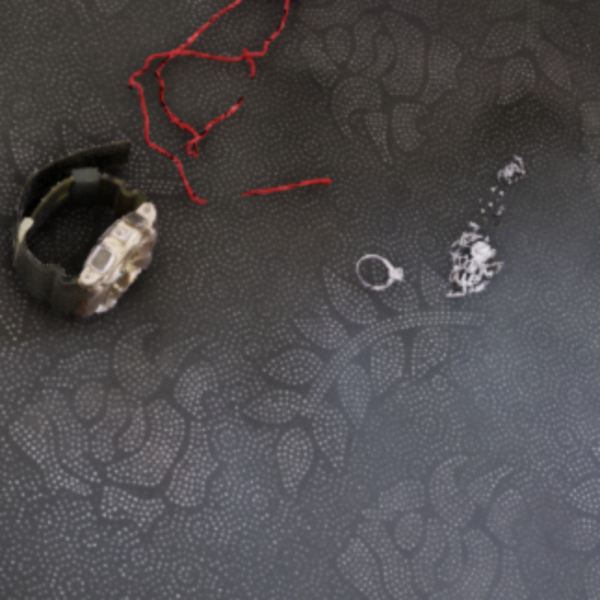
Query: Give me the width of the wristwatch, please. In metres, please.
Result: 0.07
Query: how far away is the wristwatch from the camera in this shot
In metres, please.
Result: 1.44
